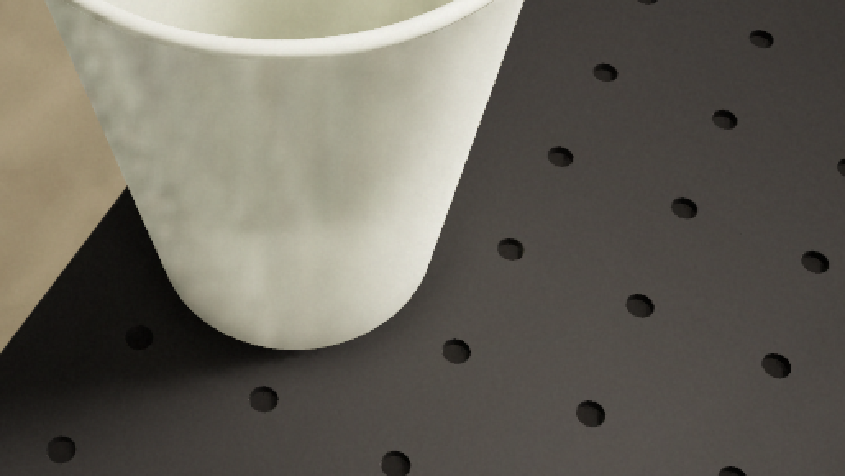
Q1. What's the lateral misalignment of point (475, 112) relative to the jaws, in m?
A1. right by 0.022

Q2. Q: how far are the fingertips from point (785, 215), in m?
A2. 0.194

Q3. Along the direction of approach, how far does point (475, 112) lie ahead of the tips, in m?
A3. 0.099

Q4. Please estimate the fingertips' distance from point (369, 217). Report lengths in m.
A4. 0.102

